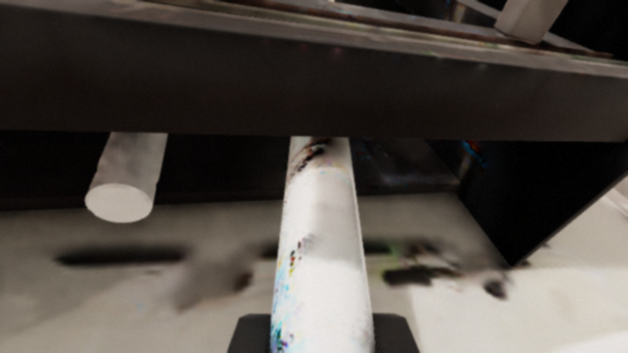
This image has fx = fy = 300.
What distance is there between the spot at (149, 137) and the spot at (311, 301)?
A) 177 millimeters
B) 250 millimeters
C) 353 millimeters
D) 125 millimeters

D

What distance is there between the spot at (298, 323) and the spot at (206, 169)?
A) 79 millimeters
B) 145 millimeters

B

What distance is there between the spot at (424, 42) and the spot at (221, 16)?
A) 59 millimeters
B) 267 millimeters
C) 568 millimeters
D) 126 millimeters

A

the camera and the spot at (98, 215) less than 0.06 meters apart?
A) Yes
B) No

B

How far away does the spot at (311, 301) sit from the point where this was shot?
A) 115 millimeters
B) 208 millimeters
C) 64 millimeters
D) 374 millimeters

C

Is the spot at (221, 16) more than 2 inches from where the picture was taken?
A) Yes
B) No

A

